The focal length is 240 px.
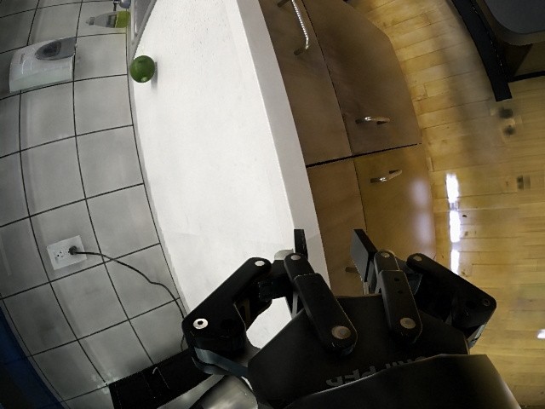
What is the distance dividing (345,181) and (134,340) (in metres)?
0.79

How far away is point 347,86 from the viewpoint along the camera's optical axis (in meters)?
0.39

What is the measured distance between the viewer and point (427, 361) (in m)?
0.03

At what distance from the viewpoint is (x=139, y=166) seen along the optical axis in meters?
0.68

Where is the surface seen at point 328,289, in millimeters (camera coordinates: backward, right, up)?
(-89, 22, -34)

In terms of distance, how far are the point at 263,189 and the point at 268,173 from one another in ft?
0.07

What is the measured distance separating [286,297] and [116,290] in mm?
725

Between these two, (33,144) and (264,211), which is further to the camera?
(33,144)

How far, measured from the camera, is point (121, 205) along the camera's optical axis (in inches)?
25.21

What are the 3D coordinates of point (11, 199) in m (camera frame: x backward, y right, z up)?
(-0.396, -0.763, 0.014)

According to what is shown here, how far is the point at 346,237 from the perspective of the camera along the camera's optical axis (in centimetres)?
34.4

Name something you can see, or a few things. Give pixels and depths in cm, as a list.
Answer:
- dispenser [53,52]: 38.7 cm
- dish soap bottle [115,22]: 53.4 cm
- cabinet door [365,85]: 44.7 cm
- power cord [71,250]: 50.4 cm
- green lime [144,70]: 38.7 cm

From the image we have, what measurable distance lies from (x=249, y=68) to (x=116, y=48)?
79.7 cm

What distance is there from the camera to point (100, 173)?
598 millimetres

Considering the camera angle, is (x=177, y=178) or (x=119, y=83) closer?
(x=177, y=178)

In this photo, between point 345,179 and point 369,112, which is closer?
point 345,179

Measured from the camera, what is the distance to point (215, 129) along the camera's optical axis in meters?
0.29

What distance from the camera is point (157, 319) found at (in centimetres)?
67.9
